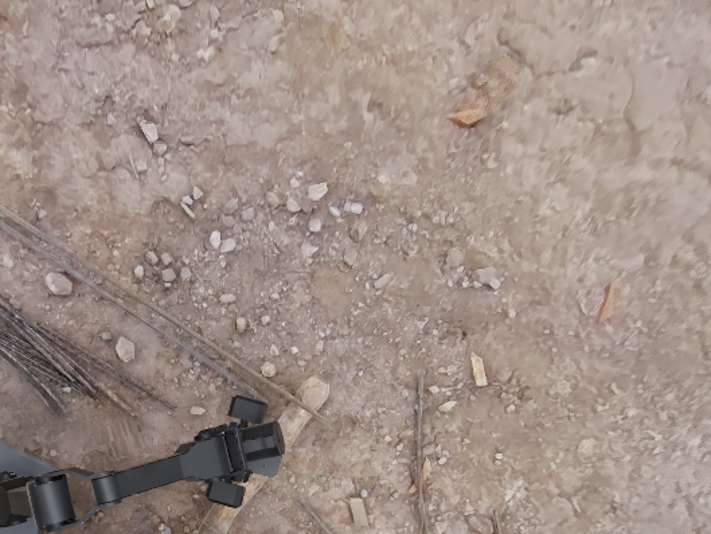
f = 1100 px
* **range the surface at 230,464 to the surface at 262,449:** 0.07 m
* **camera range to the surface at 28,527:** 1.94 m
* **the surface at 230,464 vs the surface at 243,322 nearer:** The surface at 230,464
* **the surface at 28,527 distance from the surface at 92,267:** 0.48 m
